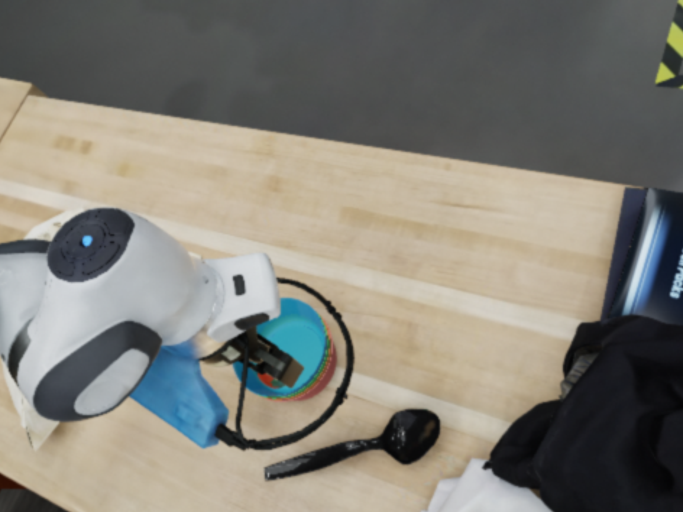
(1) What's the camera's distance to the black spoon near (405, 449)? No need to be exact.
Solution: The distance from the camera to the black spoon near (405, 449) is 31 in.
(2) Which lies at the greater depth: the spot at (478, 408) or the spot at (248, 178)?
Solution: Checking the spot at (478, 408) against the spot at (248, 178), the farther from the camera turns out to be the spot at (248, 178).
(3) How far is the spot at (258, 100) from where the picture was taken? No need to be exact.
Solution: From the viewpoint of this photo, the spot at (258, 100) is 96 in away.
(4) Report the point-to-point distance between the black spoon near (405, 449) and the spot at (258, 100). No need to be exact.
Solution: The black spoon near (405, 449) and the spot at (258, 100) sit about 73 in from each other.
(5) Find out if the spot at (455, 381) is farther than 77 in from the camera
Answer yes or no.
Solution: no
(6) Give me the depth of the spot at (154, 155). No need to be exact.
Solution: The depth of the spot at (154, 155) is 44 in.
